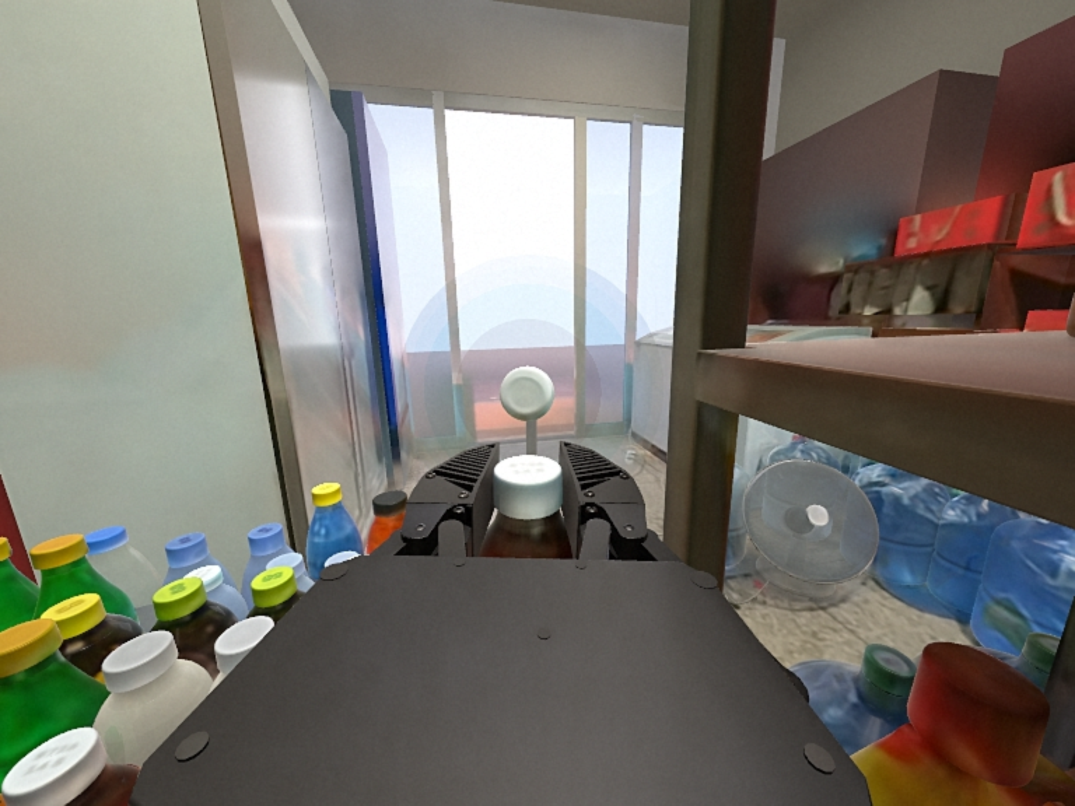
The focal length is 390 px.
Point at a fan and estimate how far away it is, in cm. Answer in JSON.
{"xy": [839, 535], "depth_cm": 124.6}
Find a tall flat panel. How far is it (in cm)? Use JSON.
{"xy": [265, 58], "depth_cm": 90.1}
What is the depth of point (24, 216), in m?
0.72
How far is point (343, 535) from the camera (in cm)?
44.6
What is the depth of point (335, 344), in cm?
128.5
